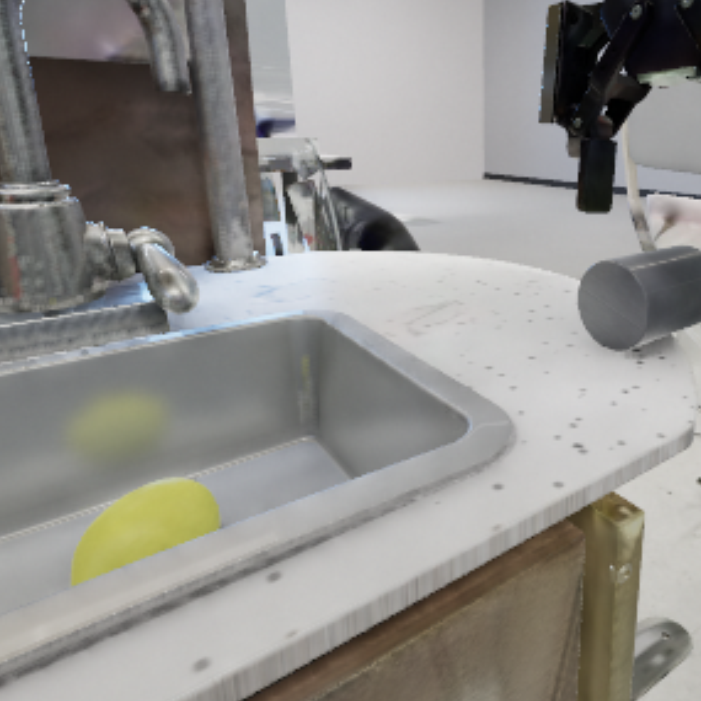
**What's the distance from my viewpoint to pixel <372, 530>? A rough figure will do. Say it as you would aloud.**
Six inches.

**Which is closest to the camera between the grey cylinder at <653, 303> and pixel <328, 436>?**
The grey cylinder at <653, 303>.

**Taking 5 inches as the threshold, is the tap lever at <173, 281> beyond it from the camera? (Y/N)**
Y.

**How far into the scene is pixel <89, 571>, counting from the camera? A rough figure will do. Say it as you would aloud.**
Nine inches.

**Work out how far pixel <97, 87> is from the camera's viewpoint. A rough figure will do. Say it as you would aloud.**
Seventeen inches.

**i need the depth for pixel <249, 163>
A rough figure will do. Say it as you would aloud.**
Nineteen inches.

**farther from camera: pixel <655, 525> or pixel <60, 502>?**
Pixel <655, 525>.

